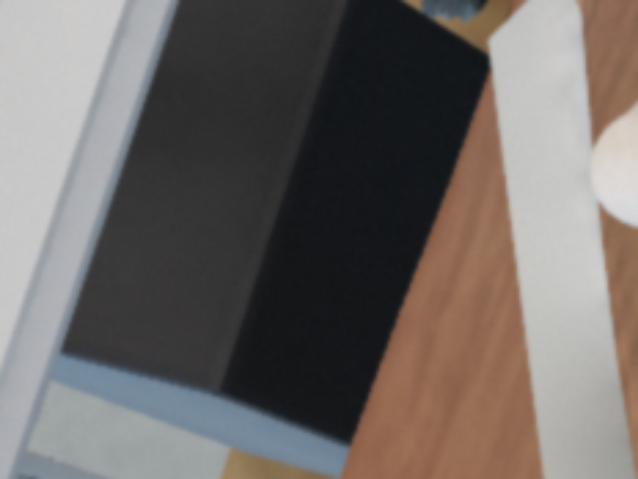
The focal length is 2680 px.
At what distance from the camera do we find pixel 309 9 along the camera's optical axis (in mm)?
963

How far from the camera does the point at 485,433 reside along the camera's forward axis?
21.72 inches

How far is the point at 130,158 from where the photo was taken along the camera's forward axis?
0.996 metres

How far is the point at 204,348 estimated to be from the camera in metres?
0.945

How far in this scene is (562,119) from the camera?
0.563 metres

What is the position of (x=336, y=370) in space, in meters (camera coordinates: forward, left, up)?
(0.980, -0.007, -0.048)

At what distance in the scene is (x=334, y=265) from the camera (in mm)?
969

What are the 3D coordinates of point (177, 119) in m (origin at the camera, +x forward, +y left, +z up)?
(0.987, 0.052, 0.044)

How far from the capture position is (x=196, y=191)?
0.970m

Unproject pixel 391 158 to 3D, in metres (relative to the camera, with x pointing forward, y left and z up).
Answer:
(0.984, -0.027, 0.030)

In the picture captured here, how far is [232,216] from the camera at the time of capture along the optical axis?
37.63 inches

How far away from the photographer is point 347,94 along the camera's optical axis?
96.1cm
